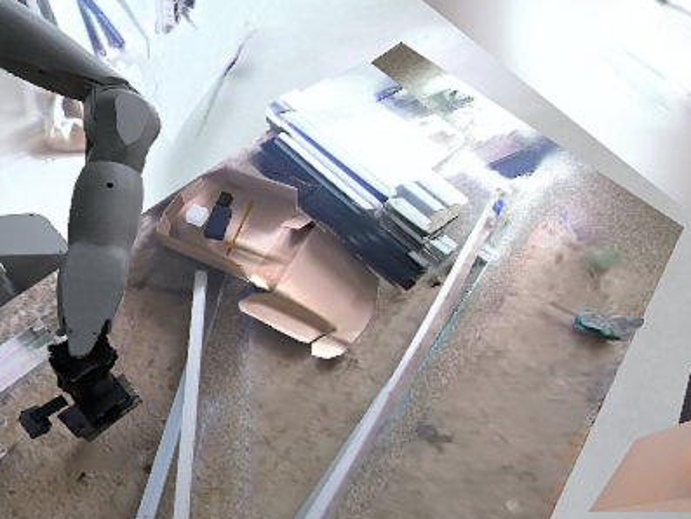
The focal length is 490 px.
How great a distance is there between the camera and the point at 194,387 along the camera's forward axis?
1025 mm

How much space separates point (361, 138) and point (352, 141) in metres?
0.058

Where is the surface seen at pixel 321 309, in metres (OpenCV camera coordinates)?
(-0.056, 0.122, 1.227)

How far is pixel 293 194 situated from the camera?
1.320 meters

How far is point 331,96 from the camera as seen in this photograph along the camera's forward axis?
5.078 ft

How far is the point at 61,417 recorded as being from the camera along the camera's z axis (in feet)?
3.030

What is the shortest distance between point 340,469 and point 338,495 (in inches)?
1.85

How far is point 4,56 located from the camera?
2.837 feet

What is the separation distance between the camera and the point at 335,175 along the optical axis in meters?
1.413

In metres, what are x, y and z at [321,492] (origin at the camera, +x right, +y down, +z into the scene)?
(-0.044, 0.455, 0.977)

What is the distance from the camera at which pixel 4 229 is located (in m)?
1.664

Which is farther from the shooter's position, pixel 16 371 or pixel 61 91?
pixel 16 371

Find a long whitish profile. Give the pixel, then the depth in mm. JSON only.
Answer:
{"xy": [359, 444], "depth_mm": 1021}

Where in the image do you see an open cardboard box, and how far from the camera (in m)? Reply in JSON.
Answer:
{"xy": [277, 262], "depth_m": 1.282}

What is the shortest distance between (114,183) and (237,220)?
1.593 ft

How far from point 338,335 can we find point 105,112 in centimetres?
66.6

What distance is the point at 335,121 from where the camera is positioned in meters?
1.467

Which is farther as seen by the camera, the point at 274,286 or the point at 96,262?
the point at 274,286

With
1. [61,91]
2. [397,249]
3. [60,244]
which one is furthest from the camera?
[60,244]
